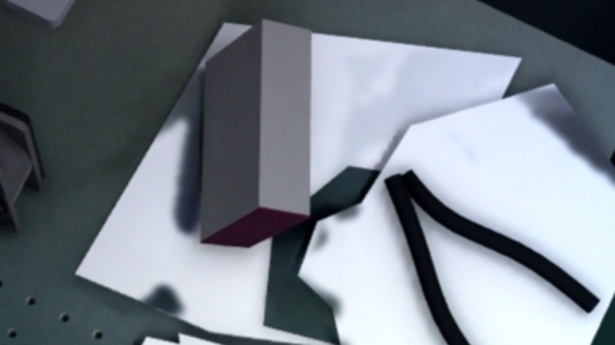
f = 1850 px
**what depth is the small box @ (259, 126) at
Use a full sentence.**
From the viewpoint of this photo, the small box @ (259, 126) is 3.8 feet away.

**What's the distance from my viewpoint to the spot at (224, 112)? Use a full sentence.**
The camera is separated from the spot at (224, 112) by 4.0 feet.

**I'd like the distance from the camera to the spot at (356, 119). Use a full sentence.**
In camera coordinates, the spot at (356, 119) has a depth of 4.2 feet.

**Camera-to-spot at (143, 192) range? Use a full sentence.**
The distance from the camera to the spot at (143, 192) is 4.1 feet.

**What's the z-distance of the spot at (123, 198) from the camera? Use a full sentence.**
The depth of the spot at (123, 198) is 4.1 feet.

